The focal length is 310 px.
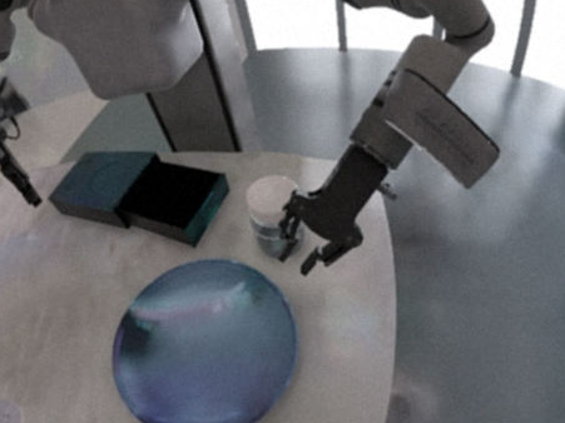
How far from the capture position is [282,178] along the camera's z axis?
41.1 centimetres

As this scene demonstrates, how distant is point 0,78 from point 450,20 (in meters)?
0.88

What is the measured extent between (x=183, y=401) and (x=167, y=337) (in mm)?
96

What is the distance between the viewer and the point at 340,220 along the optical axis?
31.1 cm

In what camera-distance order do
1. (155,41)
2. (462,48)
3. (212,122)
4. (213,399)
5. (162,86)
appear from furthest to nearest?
(212,122) → (162,86) → (155,41) → (213,399) → (462,48)

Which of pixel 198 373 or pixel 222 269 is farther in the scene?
pixel 222 269

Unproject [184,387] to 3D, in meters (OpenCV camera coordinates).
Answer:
(-0.121, 0.225, 0.336)

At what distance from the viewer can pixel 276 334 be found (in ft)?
1.21

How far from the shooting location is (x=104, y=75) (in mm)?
462

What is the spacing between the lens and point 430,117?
0.19 metres

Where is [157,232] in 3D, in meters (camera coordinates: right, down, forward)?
(-0.213, 0.033, 0.496)

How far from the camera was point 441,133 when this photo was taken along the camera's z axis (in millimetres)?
191

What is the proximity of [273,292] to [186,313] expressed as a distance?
0.428 feet

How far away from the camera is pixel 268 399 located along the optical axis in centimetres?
30.9

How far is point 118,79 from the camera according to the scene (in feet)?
1.54

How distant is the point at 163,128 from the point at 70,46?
1.273 feet

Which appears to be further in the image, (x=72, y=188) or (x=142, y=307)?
(x=72, y=188)
